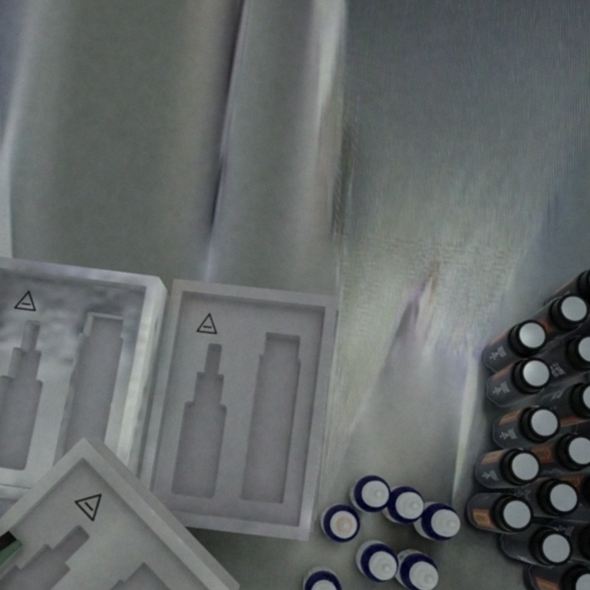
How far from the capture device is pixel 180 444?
60.8cm

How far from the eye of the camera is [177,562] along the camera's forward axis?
0.47 metres

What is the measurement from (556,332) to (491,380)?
0.262 ft

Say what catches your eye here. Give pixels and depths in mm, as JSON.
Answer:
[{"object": "dark bottle", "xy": [531, 342], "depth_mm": 648}]

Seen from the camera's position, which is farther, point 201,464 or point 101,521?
point 201,464

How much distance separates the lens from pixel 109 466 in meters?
0.46

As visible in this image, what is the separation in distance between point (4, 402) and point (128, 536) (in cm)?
18.0

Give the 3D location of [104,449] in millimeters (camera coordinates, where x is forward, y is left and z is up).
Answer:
(482, 122, -99)

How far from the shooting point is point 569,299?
65.8 centimetres

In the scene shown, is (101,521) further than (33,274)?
No

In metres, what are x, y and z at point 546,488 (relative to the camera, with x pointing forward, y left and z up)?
(0.622, -0.206, -0.158)

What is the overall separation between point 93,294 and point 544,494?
0.40 metres

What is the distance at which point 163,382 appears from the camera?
0.59 metres

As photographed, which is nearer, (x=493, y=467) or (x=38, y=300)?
(x=38, y=300)

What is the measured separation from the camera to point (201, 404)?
62.4cm

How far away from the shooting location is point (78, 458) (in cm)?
45.9

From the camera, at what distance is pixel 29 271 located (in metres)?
0.57

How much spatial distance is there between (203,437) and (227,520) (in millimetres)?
78
